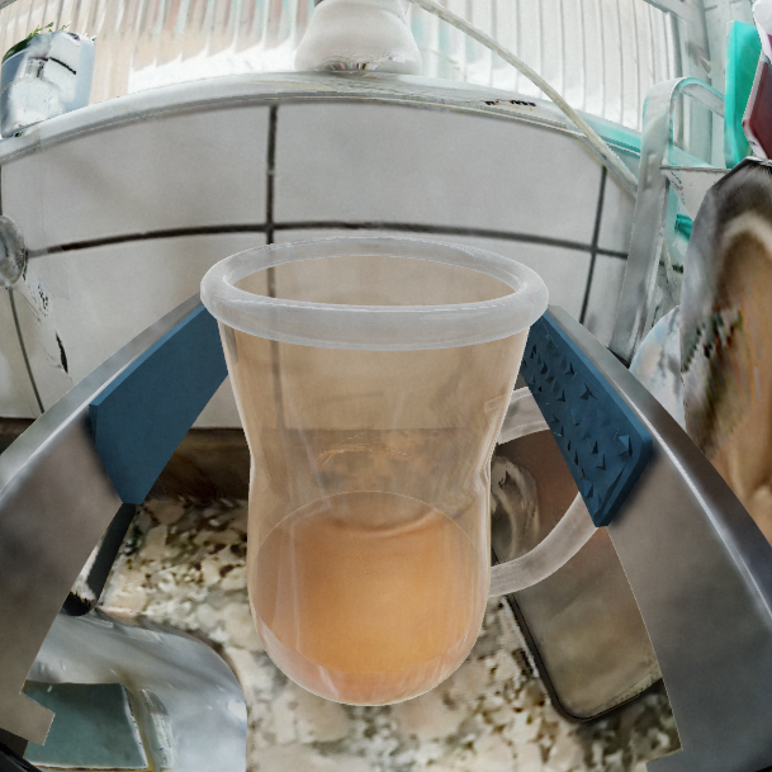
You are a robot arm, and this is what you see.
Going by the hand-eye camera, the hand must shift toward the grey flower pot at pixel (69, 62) up.
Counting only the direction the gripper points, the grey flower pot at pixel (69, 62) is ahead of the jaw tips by 11.8 centimetres.
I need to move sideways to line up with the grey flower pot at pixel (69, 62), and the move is 20.2 centimetres left.
